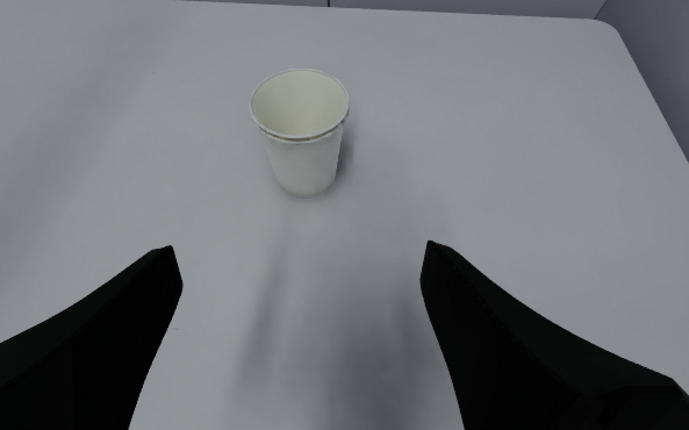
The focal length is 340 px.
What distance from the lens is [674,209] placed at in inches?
12.48

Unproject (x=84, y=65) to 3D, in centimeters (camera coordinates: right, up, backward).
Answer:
(-31.4, 18.0, -39.3)

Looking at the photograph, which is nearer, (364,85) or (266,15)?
(364,85)

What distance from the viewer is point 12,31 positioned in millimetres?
424

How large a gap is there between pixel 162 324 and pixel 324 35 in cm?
42.0

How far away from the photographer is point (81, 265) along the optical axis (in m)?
0.265

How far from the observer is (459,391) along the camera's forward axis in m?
0.100

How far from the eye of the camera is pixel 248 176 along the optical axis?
0.318m

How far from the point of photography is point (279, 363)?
0.236 meters

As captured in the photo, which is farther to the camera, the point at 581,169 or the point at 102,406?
the point at 581,169

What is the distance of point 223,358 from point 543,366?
0.726ft

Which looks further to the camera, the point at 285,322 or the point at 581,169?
the point at 581,169

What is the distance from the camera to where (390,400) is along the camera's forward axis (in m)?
0.228

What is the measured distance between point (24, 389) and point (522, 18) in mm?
574

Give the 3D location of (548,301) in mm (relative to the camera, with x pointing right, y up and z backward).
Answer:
(151, -65, -269)

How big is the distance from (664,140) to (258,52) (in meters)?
0.437

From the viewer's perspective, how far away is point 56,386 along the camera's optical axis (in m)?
0.065
